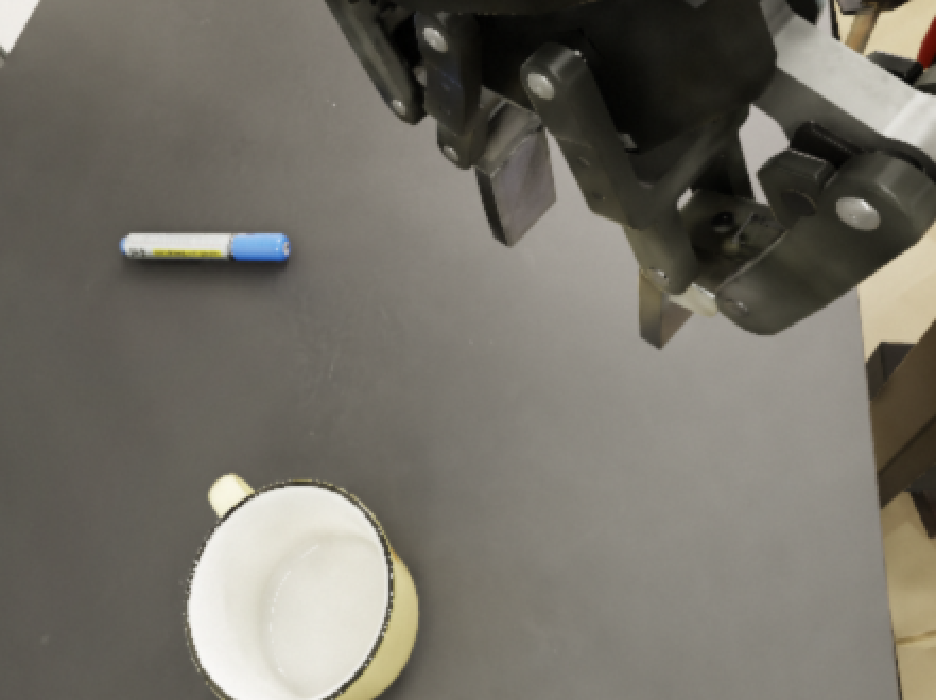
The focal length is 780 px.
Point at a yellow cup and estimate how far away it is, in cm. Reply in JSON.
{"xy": [281, 645], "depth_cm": 40.2}
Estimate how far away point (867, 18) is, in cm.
67.1
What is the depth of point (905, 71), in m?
0.112
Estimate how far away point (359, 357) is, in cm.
48.7
